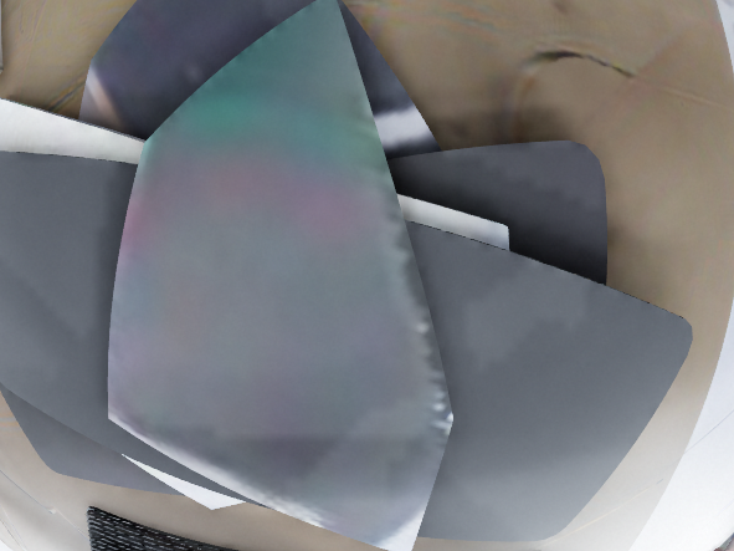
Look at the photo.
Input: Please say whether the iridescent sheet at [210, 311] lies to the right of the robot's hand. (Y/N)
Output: N.
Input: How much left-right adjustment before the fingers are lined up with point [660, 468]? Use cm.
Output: Just about 16.3 centimeters right.
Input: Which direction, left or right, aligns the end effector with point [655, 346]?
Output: Right!
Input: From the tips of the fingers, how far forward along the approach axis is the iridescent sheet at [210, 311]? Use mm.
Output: 23 millimeters.
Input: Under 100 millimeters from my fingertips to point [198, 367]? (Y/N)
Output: Y.
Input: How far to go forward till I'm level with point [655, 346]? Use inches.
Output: Looks like 0.8 inches.
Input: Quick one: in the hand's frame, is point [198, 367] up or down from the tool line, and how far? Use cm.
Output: It's 4.0 centimeters up.
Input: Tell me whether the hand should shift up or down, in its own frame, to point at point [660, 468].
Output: Shift down.
